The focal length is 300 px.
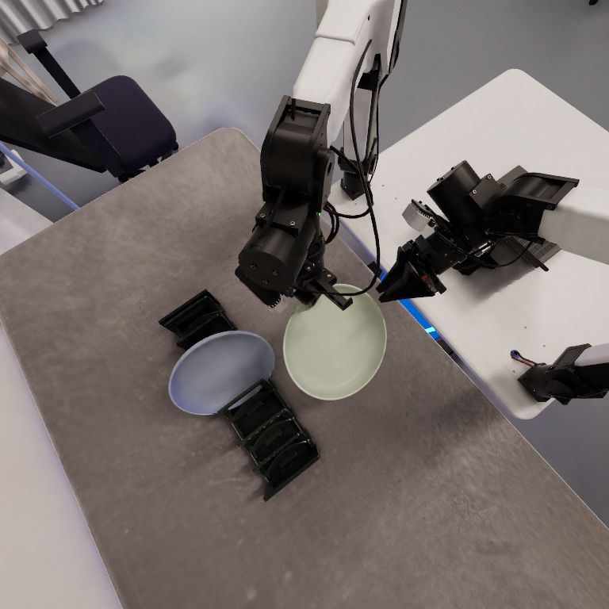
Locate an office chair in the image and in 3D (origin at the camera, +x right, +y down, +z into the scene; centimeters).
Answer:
(63, 132), at (-93.9, -66.7, 114.9)

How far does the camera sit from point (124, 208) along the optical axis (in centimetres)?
78.2

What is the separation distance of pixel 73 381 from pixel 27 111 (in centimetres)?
109.7

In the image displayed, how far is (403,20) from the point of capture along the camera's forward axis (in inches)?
14.37

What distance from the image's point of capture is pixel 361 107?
1.517 feet

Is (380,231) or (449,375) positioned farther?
(380,231)

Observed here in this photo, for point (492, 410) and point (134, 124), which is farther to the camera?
point (134, 124)

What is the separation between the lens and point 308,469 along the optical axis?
1.896 feet

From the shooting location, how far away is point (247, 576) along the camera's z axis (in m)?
0.530

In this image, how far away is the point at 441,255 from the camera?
1.430 feet

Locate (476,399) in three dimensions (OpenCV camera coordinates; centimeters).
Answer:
(35.1, 19.4, 60.4)

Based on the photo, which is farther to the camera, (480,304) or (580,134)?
(580,134)

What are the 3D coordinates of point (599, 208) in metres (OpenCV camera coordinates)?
(0.292, -0.095, 0.293)

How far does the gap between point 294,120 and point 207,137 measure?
71.3 cm

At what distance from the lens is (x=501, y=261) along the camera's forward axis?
0.688m

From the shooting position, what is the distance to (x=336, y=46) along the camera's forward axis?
278 mm

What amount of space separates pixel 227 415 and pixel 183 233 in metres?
0.461

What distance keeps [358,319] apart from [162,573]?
1.909 ft

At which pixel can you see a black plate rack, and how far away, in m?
(266, 435), 0.580 m
